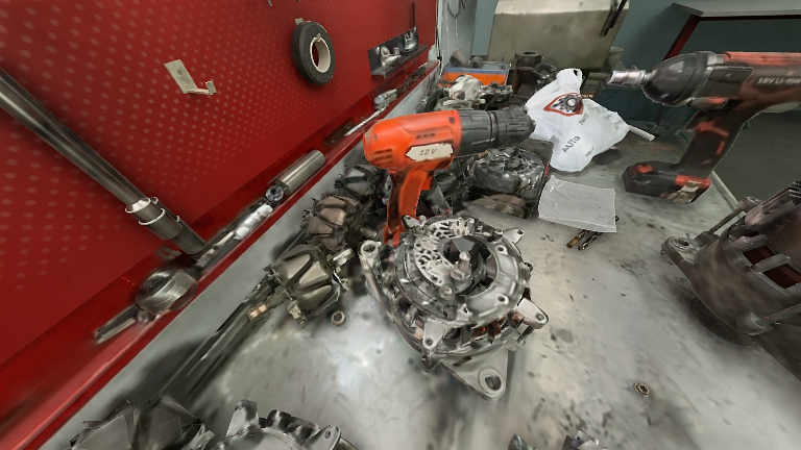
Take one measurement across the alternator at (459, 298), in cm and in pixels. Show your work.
True size ≈ 13.0 cm
Edge pixels: (404, 338), (521, 255)
Apparent size = √((521 − 404)² + (338 − 255)²) = 143 px
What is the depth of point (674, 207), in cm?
41.5
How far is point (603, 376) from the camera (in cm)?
25.3
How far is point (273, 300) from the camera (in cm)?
28.1
